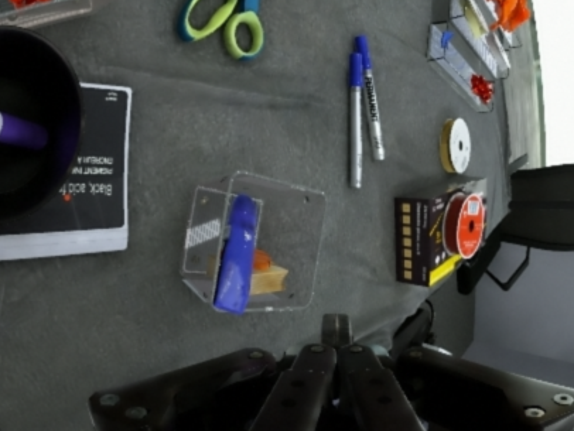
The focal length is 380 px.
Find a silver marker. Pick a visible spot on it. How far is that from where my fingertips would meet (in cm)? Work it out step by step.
Where the fingertips would meet: pixel (335, 337), depth ≈ 16.0 cm
Silver marker: pixel (369, 109), depth ≈ 47.3 cm
Ahead = object depth - fingertip depth = 47.3 - 16.0 = 31.3 cm
Right of the fingertips ≈ 4.4 cm
Down from the fingertips ≈ -17.5 cm
Total distance = √(ahead² + right² + down²) = √(31.3² + 4.4² + (-17.5)²) = 36.1 cm
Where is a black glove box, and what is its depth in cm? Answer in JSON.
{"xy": [424, 269], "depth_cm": 53.4}
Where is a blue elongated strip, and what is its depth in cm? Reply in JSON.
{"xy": [231, 274], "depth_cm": 25.7}
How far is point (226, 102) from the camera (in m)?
0.326
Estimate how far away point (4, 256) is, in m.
0.186
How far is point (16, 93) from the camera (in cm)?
15.9
